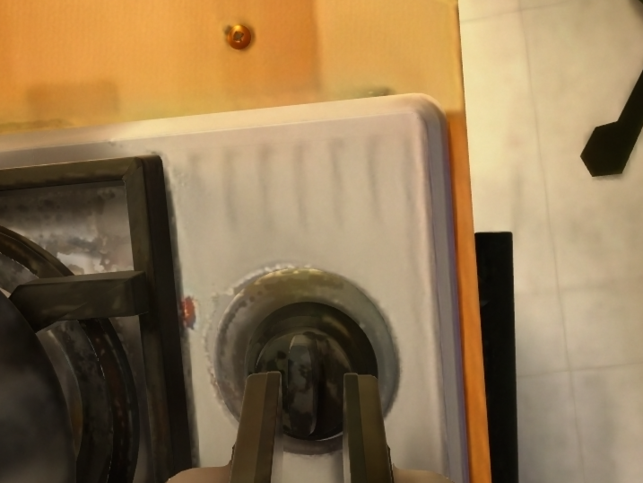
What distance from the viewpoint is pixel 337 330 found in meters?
0.167

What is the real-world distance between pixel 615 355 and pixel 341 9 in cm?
66.6

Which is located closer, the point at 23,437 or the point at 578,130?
the point at 23,437

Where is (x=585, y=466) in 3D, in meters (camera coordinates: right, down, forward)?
(0.298, 0.254, 0.752)

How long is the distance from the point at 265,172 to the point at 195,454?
82mm

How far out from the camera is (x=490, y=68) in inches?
28.75

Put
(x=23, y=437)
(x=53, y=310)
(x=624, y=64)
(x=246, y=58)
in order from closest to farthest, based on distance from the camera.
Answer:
(x=23, y=437), (x=53, y=310), (x=246, y=58), (x=624, y=64)

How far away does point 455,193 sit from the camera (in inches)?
7.32

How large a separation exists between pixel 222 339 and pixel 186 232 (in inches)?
1.21

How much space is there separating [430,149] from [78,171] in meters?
0.092

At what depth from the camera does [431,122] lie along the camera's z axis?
173 mm

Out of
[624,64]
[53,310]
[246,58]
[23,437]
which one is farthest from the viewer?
[624,64]

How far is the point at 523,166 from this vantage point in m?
0.734

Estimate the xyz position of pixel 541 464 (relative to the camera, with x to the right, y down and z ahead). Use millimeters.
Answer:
(250, 254, 758)

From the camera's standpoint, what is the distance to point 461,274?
18.7 cm

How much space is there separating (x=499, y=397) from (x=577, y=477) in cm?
59.3

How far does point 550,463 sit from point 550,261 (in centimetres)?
23.1

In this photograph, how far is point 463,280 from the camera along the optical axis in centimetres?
18.8

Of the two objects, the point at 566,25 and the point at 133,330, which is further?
the point at 566,25

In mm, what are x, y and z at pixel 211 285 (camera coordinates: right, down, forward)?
(-30, 12, 181)

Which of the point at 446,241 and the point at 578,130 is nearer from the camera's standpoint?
the point at 446,241

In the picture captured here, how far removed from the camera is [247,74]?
7.51 inches

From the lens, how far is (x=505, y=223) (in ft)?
2.433
